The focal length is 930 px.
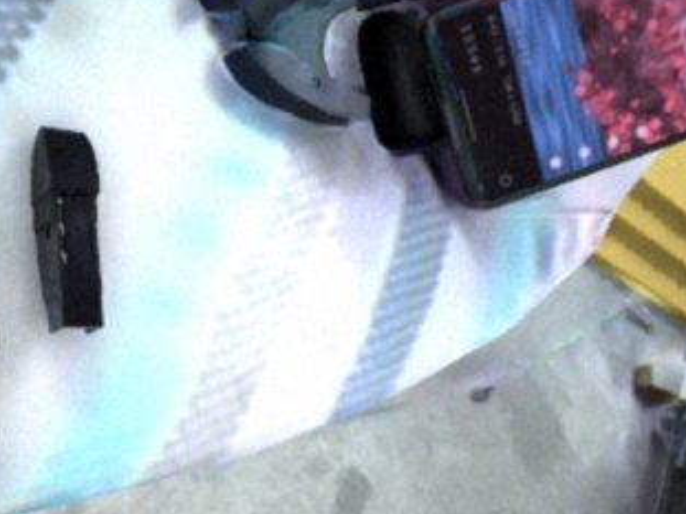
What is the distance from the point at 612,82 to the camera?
1.087 feet

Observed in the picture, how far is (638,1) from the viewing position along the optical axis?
0.322 m

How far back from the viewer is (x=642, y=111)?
1.105ft

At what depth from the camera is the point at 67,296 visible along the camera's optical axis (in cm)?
22.0

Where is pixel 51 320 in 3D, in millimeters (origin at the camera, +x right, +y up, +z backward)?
(-71, -16, -222)

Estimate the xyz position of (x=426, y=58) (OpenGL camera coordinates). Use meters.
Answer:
(0.029, 0.069, -0.322)

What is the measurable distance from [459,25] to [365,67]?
0.115 feet

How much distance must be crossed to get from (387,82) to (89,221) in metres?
0.130

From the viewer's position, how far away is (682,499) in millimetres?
1620

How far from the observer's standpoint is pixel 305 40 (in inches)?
11.75

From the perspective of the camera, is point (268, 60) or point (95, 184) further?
point (268, 60)

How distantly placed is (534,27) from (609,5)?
0.027m

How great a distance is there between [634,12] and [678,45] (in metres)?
0.021

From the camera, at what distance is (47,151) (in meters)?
0.227

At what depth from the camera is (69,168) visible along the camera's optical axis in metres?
0.229

